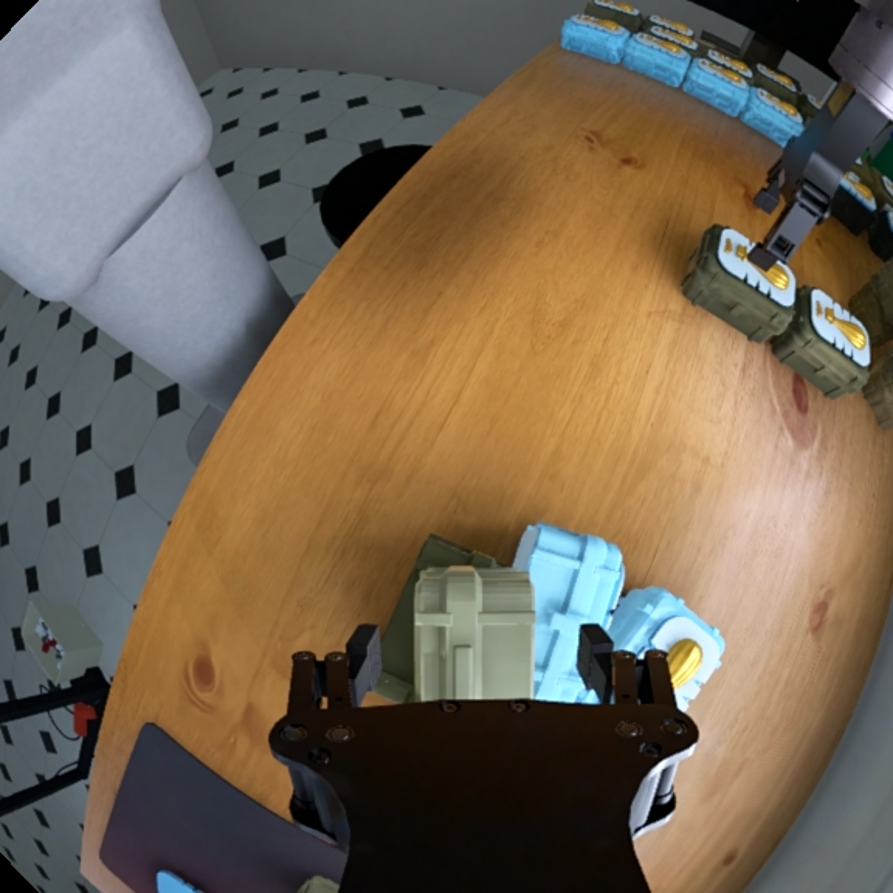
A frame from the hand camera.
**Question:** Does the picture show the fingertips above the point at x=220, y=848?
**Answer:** Yes.

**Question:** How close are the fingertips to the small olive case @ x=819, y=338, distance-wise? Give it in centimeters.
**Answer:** 35.5 centimeters.

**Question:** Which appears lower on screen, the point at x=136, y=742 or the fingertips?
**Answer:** The point at x=136, y=742 is lower in the 2D image.

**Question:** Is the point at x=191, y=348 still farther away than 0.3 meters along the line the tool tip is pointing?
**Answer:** No

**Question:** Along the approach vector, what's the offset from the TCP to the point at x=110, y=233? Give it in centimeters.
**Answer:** It's 4.8 centimeters.

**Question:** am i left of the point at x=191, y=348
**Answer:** No

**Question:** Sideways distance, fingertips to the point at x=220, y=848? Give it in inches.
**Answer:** 8.3 inches left to line up with the point at x=220, y=848.

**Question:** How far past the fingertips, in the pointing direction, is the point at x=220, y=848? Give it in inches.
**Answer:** 2.3 inches.

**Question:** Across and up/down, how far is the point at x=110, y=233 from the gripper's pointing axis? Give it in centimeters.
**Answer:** The in-plane displacement from the gripper axis to the point at x=110, y=233 amounts to 23.4 centimeters left and 20.7 centimeters up.

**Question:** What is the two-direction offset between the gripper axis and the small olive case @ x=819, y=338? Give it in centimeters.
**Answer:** Aligning the claw with the small olive case @ x=819, y=338 in the gripper's frame takes 28.9 centimeters right and 15.9 centimeters up.

